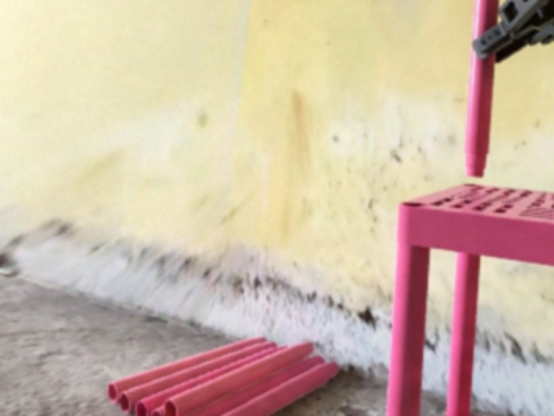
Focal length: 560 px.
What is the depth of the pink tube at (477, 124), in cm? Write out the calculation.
Physical size ≈ 11.8 cm
Edge pixels: (474, 176), (482, 60)
Size in the image = √((482 - 474)² + (176 - 60)²) = 116 px
Depth = focal length × physical size / size in the image = 560 × 11.8 / 116 = 57.0 cm
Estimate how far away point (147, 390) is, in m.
0.683
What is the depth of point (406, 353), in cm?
40.6
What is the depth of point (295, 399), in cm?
71.2
